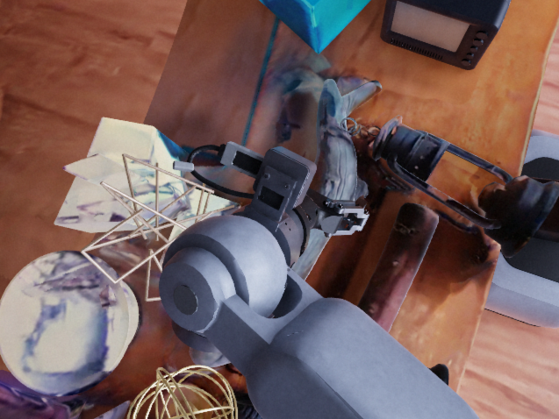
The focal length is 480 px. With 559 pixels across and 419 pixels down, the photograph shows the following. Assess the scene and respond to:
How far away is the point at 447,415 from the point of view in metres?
0.319

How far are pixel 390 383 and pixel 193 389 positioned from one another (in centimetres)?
48.4

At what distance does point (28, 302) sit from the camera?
818 millimetres

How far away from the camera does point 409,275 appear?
79.0 centimetres

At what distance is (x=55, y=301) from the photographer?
0.820 m

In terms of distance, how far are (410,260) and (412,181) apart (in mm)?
132

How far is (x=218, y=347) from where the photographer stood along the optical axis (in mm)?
341

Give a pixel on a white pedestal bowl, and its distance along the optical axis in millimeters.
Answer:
[59, 297], 820 millimeters

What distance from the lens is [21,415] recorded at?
2.538ft

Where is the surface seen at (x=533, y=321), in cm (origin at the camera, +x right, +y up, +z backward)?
(70.8, -31.1, -133.6)

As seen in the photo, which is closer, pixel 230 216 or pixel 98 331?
pixel 230 216

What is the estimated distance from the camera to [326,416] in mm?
299

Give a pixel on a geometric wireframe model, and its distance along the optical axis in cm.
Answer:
(204, 209), 81.9 cm

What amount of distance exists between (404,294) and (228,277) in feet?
1.737

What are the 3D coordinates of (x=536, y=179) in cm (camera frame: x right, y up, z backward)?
(63.6, 7.5, -118.8)

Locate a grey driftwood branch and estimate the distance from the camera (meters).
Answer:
[336, 165], 0.794 meters

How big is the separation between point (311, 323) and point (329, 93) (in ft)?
1.938

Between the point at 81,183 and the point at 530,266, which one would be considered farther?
the point at 530,266

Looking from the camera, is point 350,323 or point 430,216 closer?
point 350,323

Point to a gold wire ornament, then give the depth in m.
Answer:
(196, 397), 0.836 m

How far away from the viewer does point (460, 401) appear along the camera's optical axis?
1.116ft
